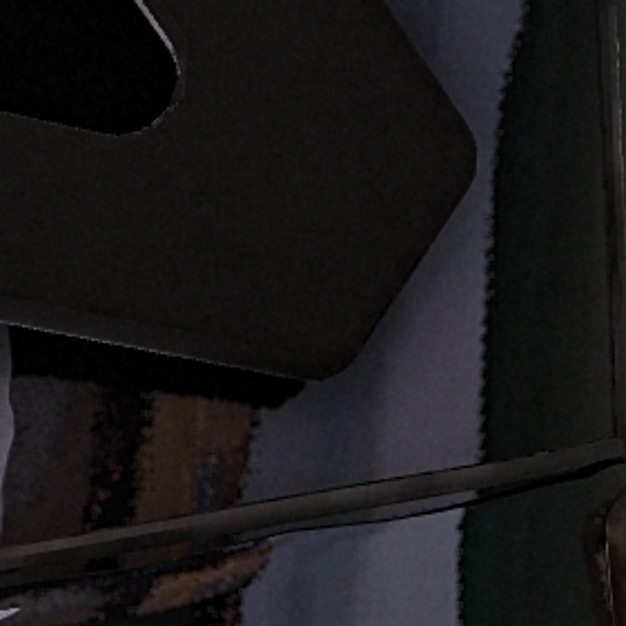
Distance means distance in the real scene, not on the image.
Input: So how far is the point at x=546, y=16 from the point at x=45, y=197?
Output: Somewhere around 0.042 m.
Input: How far does the point at x=468, y=266 lie from the point of view of this shot?
Output: The point at x=468, y=266 sits about 0.080 m away.
Input: Please report the distance between the lens and the point at x=515, y=486.
Output: 0.079 m from the camera.
Input: Which of the point at x=72, y=137 and the point at x=546, y=16 is the camera farther from?
Output: The point at x=546, y=16 is further away.
Input: What is the depth value of the point at x=375, y=232?
Output: 0.066 m.
